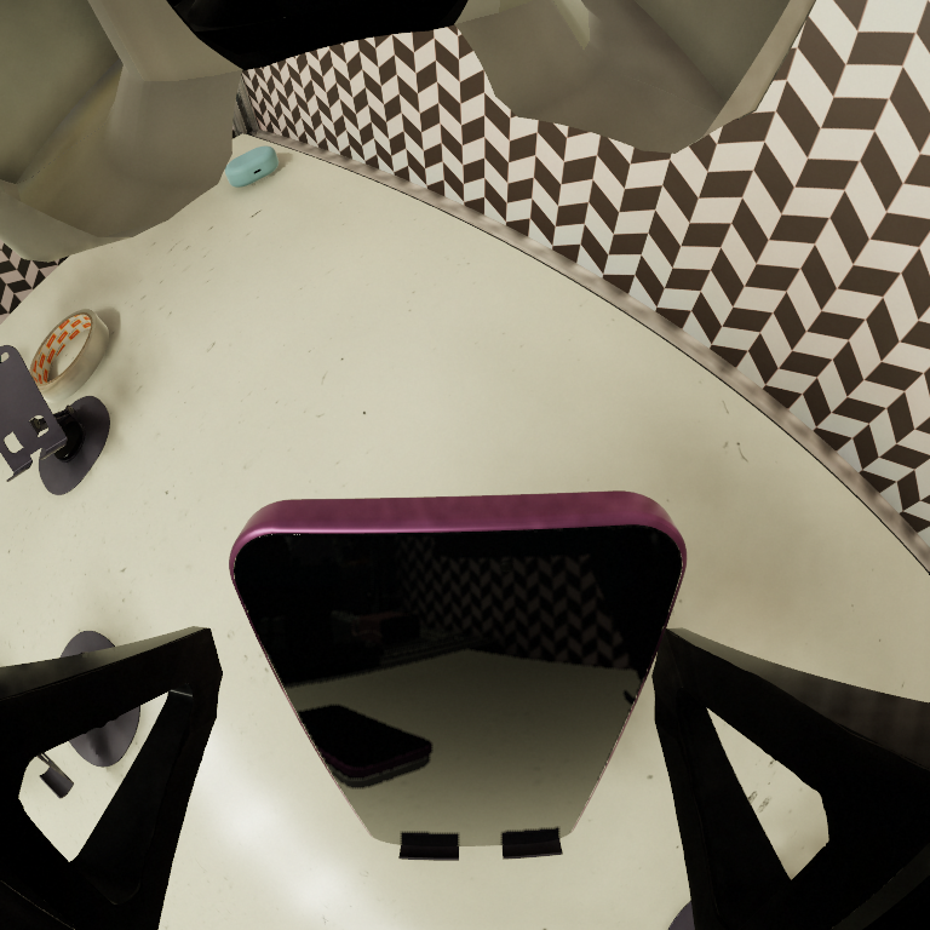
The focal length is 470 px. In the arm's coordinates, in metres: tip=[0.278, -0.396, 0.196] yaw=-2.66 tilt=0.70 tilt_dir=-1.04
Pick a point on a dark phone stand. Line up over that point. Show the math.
Dark phone stand: pixel (70, 440)
Where the gripper would land: (461, 669)
Gap right in the picture ≈ -0.300 m
Gap up in the picture ≈ 0.132 m
Picture right, in the arm's axes = (cos(yaw), sin(yaw)) = (cos(-2.66), sin(-2.66)) = (-0.886, -0.463)
Picture up, in the arm's axes = (-sin(yaw), cos(yaw)) = (0.463, -0.886)
Move = gap right · picture right + gap up · picture up = -0.300 · (-0.886, -0.463) + 0.132 · (0.463, -0.886) = (0.327, 0.022) m
Target = tip + move = (0.278, -0.396) + (0.327, 0.022) = (0.605, -0.374) m
Distance to move = √(0.327² + 0.022²) = 0.328 m
Lined up before the move (within 0.02 m)? 0.328 ≥ 0.02, so no
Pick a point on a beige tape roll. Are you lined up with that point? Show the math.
Beige tape roll: pixel (57, 389)
Where the gripper would land: (461, 669)
Gap right in the picture ≈ -0.340 m
Gap up in the picture ≈ 0.179 m
Picture right, in the arm's axes = (cos(yaw), sin(yaw)) = (cos(-2.66), sin(-2.66)) = (-0.886, -0.463)
Picture up, in the arm's axes = (-sin(yaw), cos(yaw)) = (0.463, -0.886)
Move = gap right · picture right + gap up · picture up = -0.340 · (-0.886, -0.463) + 0.179 · (0.463, -0.886) = (0.384, -0.001) m
Target = tip + move = (0.278, -0.396) + (0.384, -0.001) = (0.662, -0.397) m
Distance to move = √(0.384² + (-0.001)²) = 0.384 m
Lined up (within 0.02 m)? 0.384 ≥ 0.02, so no
